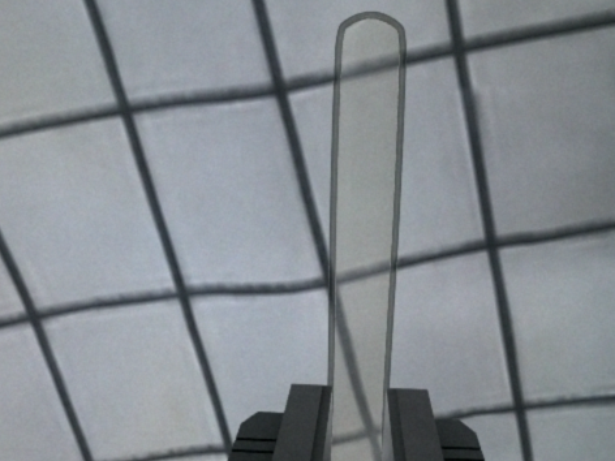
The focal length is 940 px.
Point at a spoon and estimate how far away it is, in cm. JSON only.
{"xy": [358, 250], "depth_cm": 14.1}
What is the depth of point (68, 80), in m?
0.204
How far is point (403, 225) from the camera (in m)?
0.212
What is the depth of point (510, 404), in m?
0.236
